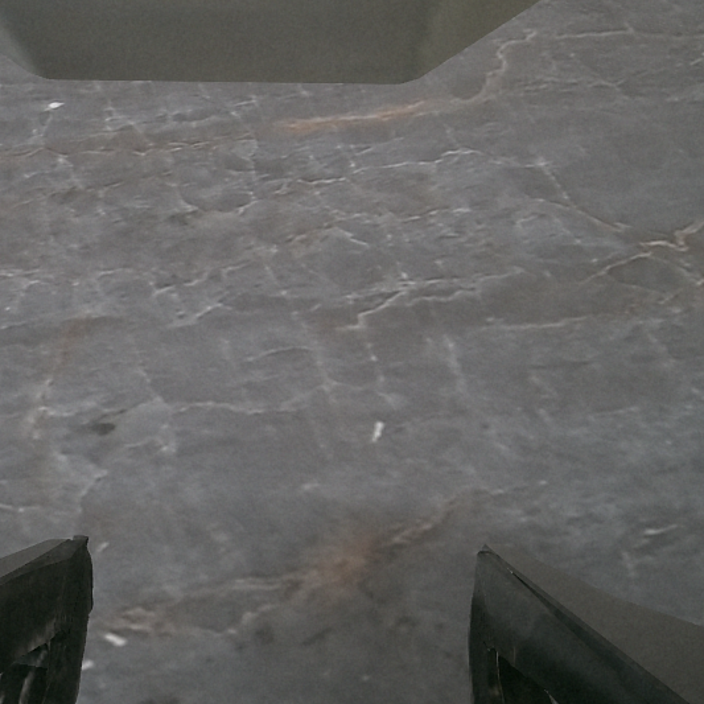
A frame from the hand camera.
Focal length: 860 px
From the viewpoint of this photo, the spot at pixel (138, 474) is 202 mm away.
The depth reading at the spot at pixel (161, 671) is 171 mm.
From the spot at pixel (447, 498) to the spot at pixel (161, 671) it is 75 mm.
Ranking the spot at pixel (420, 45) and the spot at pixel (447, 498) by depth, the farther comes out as the spot at pixel (447, 498).
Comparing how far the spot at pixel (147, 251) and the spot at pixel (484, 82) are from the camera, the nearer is the spot at pixel (147, 251).
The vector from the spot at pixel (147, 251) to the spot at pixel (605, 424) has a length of 139 mm.
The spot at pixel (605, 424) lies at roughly 222 mm from the camera.
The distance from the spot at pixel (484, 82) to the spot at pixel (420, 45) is 312 mm.
